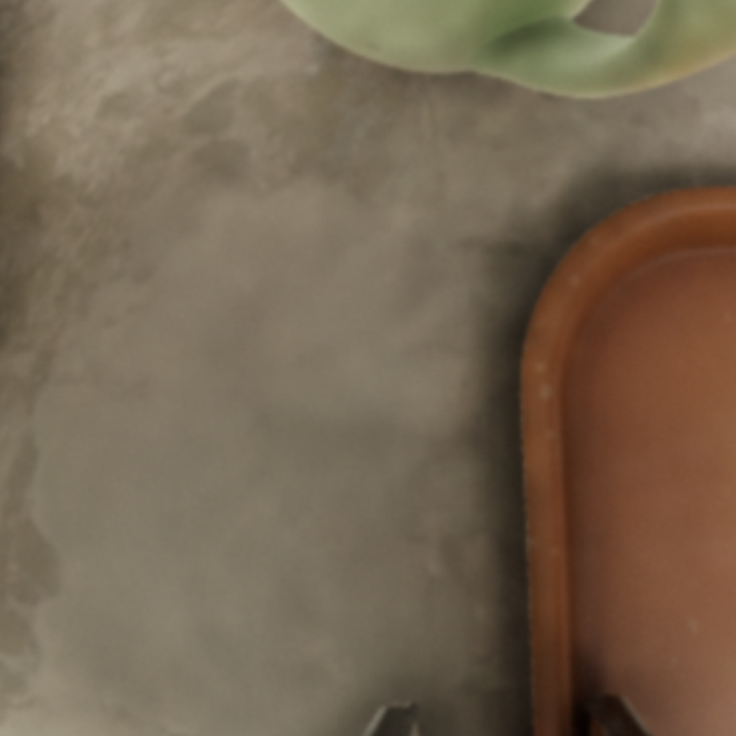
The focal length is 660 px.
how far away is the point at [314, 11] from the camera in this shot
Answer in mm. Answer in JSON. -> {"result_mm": 98}
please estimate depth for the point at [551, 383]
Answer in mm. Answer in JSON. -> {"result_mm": 98}
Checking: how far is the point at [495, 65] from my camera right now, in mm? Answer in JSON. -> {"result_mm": 99}
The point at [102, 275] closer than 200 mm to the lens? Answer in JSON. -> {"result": true}
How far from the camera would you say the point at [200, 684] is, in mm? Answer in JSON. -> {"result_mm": 120}
